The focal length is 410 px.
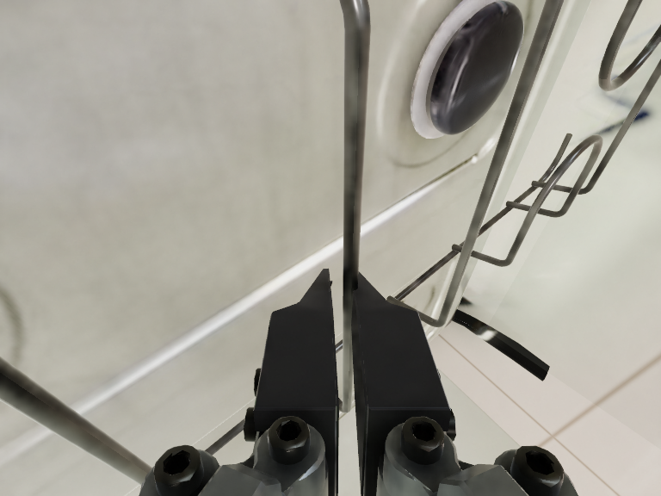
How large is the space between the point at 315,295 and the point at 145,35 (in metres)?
0.080

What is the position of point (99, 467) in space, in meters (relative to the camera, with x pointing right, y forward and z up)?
(-0.113, 0.202, -0.107)

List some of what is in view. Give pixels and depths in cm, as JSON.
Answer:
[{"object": "dark wire stove grate", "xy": [528, 69], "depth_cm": 9.5}, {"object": "small black disc", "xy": [484, 52], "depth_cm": 18.2}]

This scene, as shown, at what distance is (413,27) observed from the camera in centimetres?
17.2

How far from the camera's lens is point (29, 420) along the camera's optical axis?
0.524ft

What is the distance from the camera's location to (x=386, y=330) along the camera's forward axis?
7.8cm

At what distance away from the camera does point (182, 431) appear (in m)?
0.237

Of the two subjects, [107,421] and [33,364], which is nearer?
[33,364]

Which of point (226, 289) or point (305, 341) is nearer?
point (305, 341)

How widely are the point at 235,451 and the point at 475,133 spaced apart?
0.958 feet

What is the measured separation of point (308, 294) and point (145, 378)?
0.128m

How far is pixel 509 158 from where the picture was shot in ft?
1.021

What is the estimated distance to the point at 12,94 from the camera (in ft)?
0.312

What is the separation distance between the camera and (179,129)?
12.8cm

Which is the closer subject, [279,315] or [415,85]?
[279,315]

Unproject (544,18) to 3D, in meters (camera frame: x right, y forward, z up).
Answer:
(0.045, 0.087, 0.048)

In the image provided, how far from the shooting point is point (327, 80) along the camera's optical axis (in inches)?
6.12

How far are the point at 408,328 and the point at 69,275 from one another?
113mm
